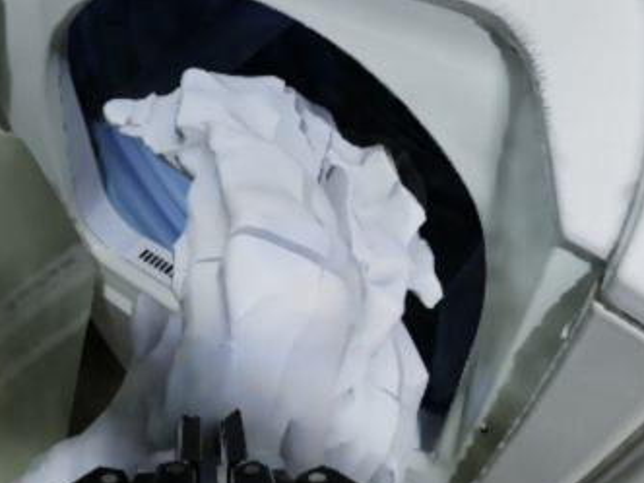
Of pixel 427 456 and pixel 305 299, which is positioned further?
pixel 427 456

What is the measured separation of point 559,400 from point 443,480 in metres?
0.253

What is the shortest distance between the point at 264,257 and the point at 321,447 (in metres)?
0.093

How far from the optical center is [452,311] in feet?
2.405

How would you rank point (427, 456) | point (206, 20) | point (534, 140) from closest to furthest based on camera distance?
point (534, 140)
point (427, 456)
point (206, 20)

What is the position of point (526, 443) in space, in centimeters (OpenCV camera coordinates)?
(12.1, 10.9, 31.9)

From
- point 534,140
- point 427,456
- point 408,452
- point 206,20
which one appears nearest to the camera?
point 534,140

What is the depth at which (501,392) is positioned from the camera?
0.345 metres

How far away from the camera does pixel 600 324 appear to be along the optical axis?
0.225 m

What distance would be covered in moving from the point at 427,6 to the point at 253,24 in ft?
1.973

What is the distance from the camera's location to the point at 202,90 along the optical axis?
0.369m

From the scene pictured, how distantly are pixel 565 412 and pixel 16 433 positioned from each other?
16.29 inches

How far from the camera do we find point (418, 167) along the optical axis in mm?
1074

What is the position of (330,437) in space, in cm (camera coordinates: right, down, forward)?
(0.6, 9.2, 27.5)

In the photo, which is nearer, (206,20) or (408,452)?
(408,452)

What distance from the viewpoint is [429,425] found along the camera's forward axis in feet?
1.794

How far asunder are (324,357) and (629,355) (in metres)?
0.131

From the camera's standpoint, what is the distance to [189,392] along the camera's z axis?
0.642ft

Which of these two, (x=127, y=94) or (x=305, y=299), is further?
(x=127, y=94)

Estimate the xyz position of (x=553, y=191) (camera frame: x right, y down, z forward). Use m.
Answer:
(0.098, -0.024, 0.243)

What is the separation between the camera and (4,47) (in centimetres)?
49.6

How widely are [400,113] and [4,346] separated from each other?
828 mm

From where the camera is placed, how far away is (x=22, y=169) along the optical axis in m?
0.490
